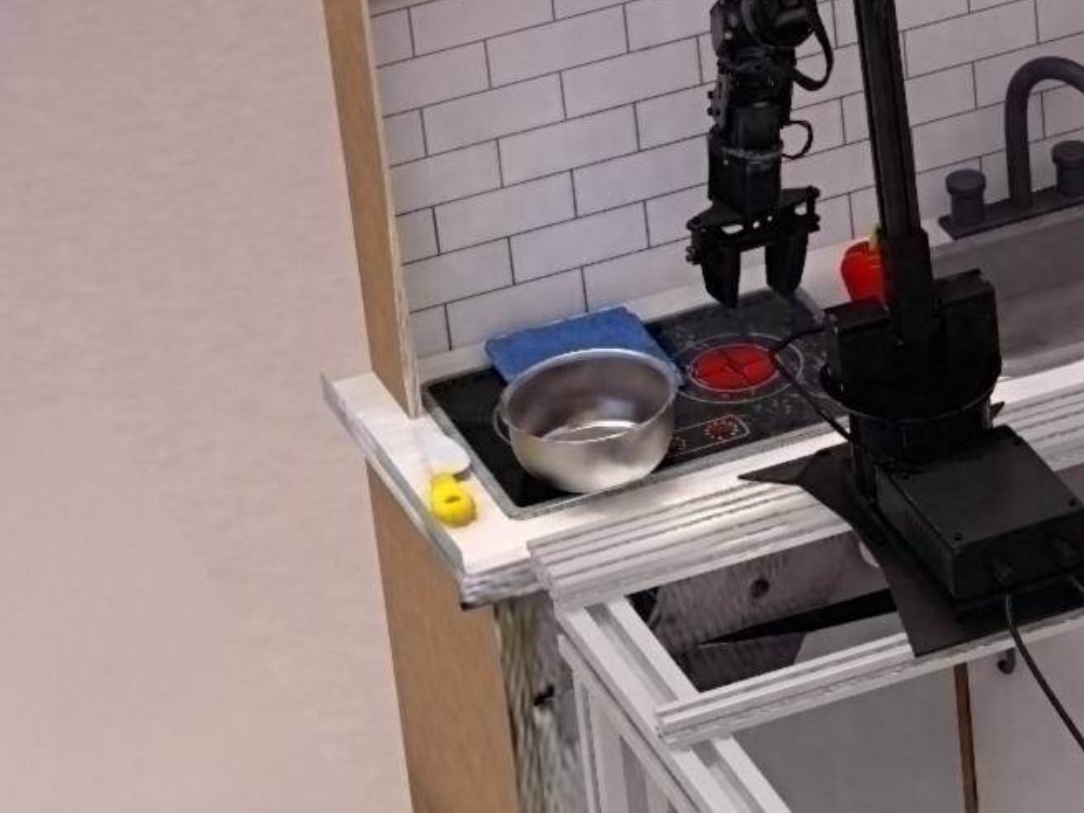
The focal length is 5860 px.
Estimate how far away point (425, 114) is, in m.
3.841
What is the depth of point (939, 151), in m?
4.009
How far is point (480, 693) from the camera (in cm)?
379.9
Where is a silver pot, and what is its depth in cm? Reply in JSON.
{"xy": [577, 435], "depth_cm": 380.2}
